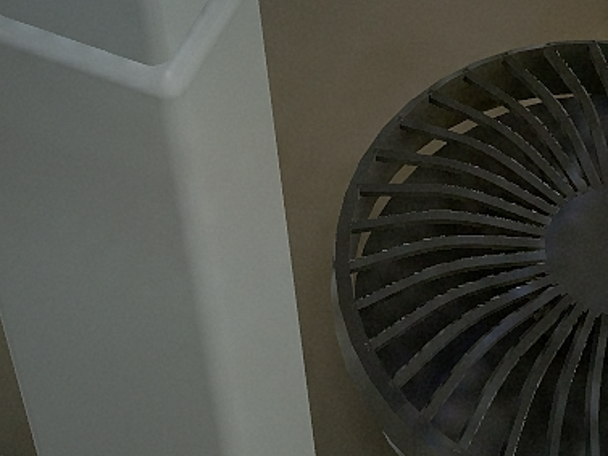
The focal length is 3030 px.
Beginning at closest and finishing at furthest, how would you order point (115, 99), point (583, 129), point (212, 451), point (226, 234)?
point (115, 99) → point (226, 234) → point (212, 451) → point (583, 129)

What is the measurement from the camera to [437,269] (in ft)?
3.587

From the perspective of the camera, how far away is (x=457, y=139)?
1.127 m

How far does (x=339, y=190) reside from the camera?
123.5 cm

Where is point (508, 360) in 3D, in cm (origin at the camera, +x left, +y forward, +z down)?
(-7.3, 107.4, 4.7)

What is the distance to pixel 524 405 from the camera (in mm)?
1067

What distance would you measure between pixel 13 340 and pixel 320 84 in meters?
0.367

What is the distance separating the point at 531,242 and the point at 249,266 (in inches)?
9.77

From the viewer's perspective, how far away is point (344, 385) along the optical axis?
1.180 meters

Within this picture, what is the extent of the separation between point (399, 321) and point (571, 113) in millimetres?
142

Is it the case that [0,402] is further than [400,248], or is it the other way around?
[0,402]

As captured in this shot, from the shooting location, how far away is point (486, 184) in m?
1.117

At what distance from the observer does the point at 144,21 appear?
76.6 cm

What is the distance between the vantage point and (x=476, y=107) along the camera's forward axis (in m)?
1.172

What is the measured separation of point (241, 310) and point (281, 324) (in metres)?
0.041

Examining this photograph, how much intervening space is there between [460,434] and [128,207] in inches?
10.60

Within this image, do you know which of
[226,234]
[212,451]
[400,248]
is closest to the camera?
[226,234]

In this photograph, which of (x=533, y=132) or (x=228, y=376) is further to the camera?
(x=533, y=132)

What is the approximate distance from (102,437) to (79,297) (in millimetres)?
80

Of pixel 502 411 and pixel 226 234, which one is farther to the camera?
pixel 502 411

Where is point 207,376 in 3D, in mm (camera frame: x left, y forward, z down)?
(28, 888, 43)

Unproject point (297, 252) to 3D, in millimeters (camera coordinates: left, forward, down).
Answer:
(3, 1219, 10)

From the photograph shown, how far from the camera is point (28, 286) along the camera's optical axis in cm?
89.4
